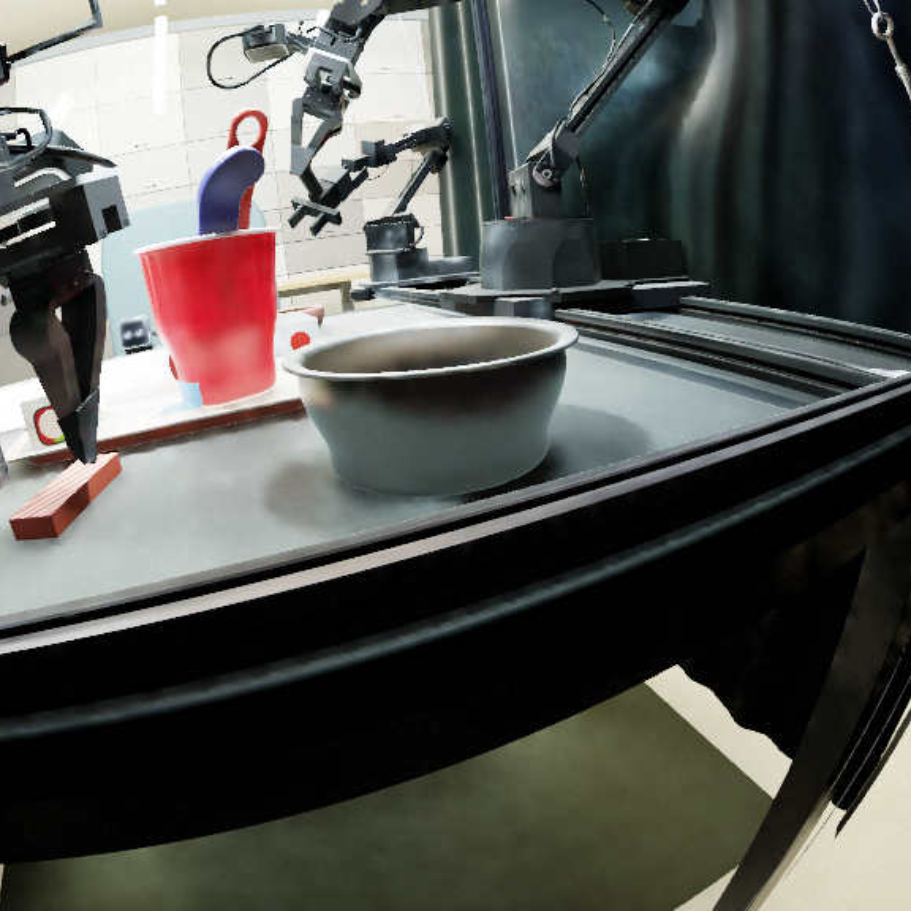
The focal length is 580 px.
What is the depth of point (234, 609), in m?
0.12
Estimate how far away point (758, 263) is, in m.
0.49
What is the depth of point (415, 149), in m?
1.12
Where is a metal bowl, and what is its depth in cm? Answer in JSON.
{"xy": [449, 435], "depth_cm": 19.4}
